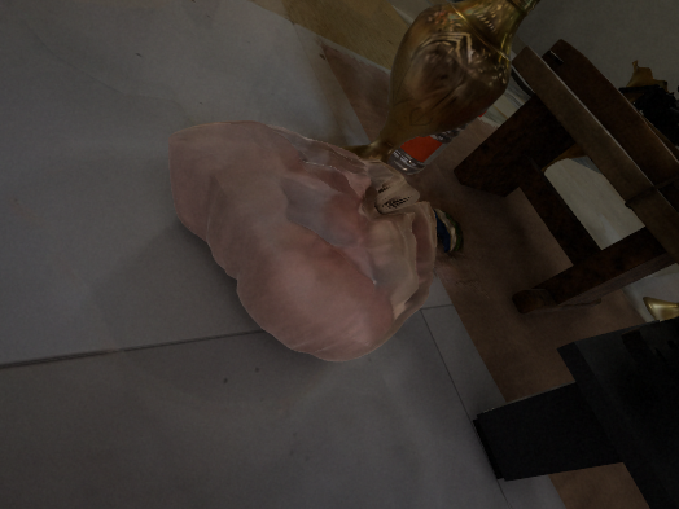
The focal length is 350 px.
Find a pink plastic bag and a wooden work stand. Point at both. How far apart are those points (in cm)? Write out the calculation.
Pink plastic bag: pixel (338, 240), depth ≈ 22.7 cm
Wooden work stand: pixel (548, 117), depth ≈ 58.1 cm
Gap in the image plane ≈ 38.3 cm
Depth gap = 58.1 - 22.7 = 35.4 cm
Total distance = √(gap in the image plane² + depth gap²) = √(38.3² + 35.4²) = 52.2 cm
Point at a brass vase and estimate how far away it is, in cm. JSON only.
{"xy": [473, 56], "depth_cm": 31.3}
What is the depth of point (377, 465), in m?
0.269
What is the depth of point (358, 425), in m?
0.279
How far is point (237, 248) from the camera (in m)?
0.229
